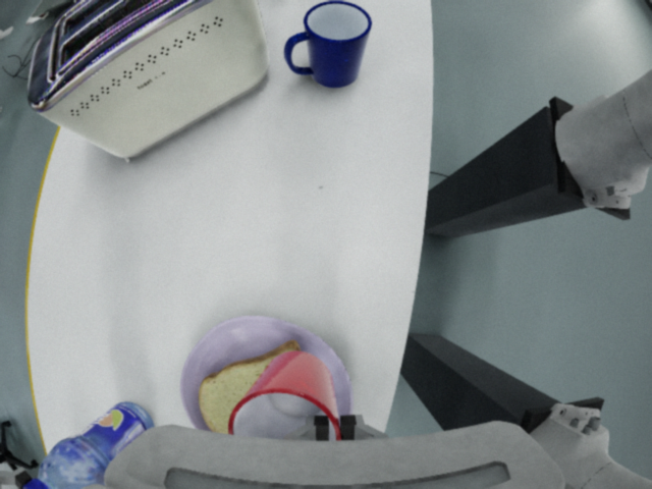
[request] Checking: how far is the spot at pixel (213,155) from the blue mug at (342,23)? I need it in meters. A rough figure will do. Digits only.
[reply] 0.23
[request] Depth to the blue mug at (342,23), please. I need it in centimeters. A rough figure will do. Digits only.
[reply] 29
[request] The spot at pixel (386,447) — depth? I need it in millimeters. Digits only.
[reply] 115
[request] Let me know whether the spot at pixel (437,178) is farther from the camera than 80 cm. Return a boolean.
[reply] true
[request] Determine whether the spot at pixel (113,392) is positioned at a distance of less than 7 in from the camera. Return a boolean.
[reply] false
